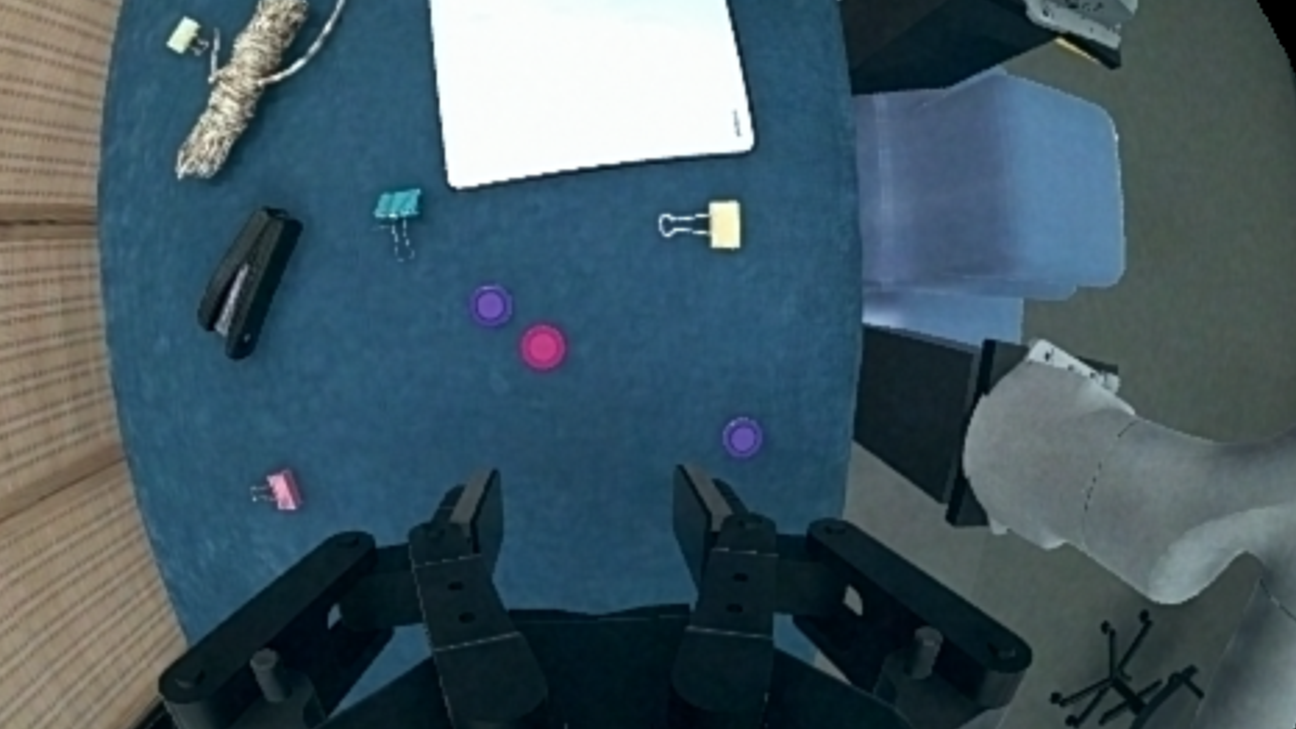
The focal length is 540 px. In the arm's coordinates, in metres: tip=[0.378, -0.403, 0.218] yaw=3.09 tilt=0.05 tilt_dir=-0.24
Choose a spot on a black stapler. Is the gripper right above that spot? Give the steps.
Black stapler: pixel (240, 285)
Spot straight below the gripper: (595, 364)
Offset right in the picture ≈ -0.279 m
Offset up in the picture ≈ 0.074 m
Picture right, in the arm's axes = (cos(yaw), sin(yaw)) = (cos(3.09), sin(3.09)) = (-0.999, 0.052)
Picture up, in the arm's axes = (-sin(yaw), cos(yaw)) = (-0.052, -0.999)
Move = offset right * picture right + offset up * picture up = -0.279 * (-0.999, 0.052) + 0.074 * (-0.052, -0.999) = (0.275, -0.088) m
Target = tip + move = (0.378, -0.403) + (0.275, -0.088) = (0.653, -0.491) m
Distance to move = sqrt(0.275^2 + (-0.088)^2) = 0.289 m
Lined up (within 0.02 m)? 0.289 >= 0.02, so no
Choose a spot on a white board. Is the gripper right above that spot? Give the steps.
White board: pixel (590, 26)
Spot straight below the gripper: (595, 364)
Offset right in the picture ≈ -0.001 m
Offset up in the picture ≈ 0.254 m
Picture right, in the arm's axes = (cos(yaw), sin(yaw)) = (cos(3.09), sin(3.09)) = (-0.999, 0.052)
Picture up, in the arm's axes = (-sin(yaw), cos(yaw)) = (-0.052, -0.999)
Move = offset right * picture right + offset up * picture up = -0.001 * (-0.999, 0.052) + 0.254 * (-0.052, -0.999) = (-0.012, -0.254) m
Target = tip + move = (0.378, -0.403) + (-0.012, -0.254) = (0.366, -0.657) m
Distance to move = sqrt((-0.012)^2 + (-0.254)^2) = 0.254 m
Lined up (within 0.02 m)? 0.254 >= 0.02, so no
